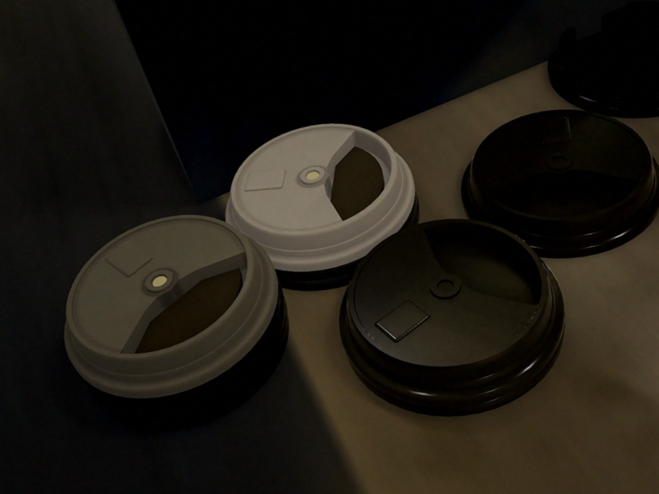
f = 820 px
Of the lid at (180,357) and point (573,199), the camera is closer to the lid at (180,357).
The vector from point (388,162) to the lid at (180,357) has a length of 14.3 cm.
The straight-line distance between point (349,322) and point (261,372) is 4.2 cm.
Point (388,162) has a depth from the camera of 39.5 cm.
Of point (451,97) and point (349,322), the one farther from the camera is point (451,97).
